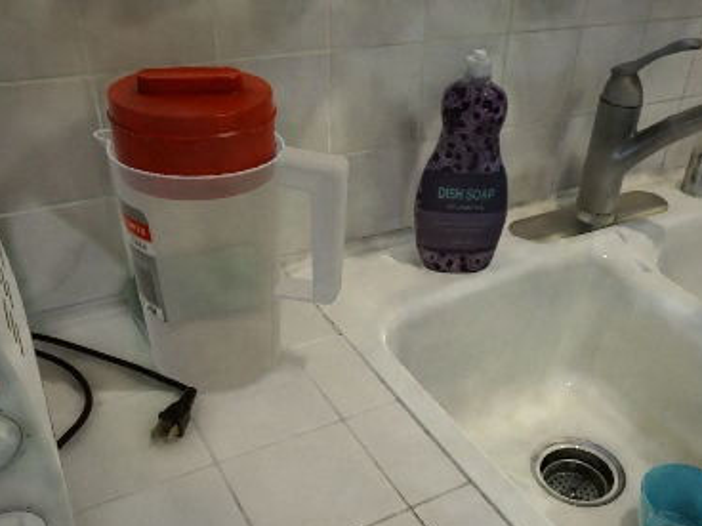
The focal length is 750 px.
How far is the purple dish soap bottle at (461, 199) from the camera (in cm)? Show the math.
Physical size ≈ 21.1 cm
Edges: (461, 78), (461, 273)
Size in pixels = 273 - 78 = 195 px
Depth = focal length × physical size / size in pixels = 750 × 21.1 / 195 = 81.2 cm
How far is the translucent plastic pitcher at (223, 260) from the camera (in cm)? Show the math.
Physical size ≈ 16.7 cm
Edges: (132, 259), (343, 262)
Size in pixels = √((343 - 132)² + (262 - 259)²) = 211 px
Depth = focal length × physical size / size in pixels = 750 × 16.7 / 211 = 59.4 cm
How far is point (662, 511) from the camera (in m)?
0.848
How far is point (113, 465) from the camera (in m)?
0.578
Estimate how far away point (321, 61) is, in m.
0.723
